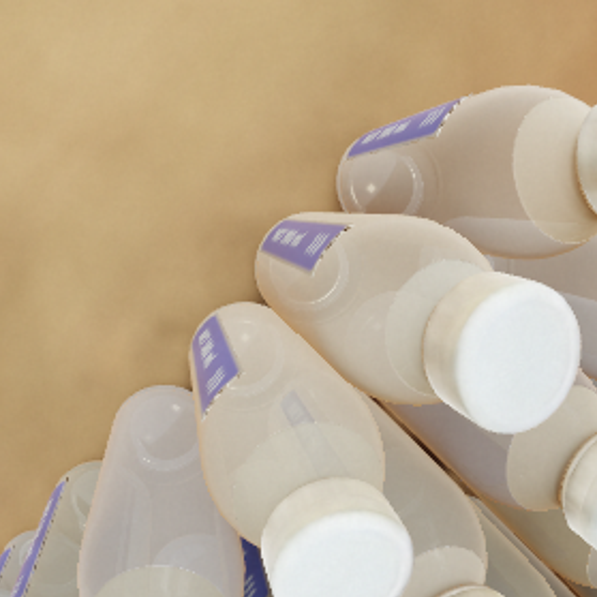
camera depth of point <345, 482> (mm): 125
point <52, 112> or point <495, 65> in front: point <52, 112>
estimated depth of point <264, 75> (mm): 291
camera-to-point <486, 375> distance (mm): 110
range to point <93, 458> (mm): 301
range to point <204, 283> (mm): 300
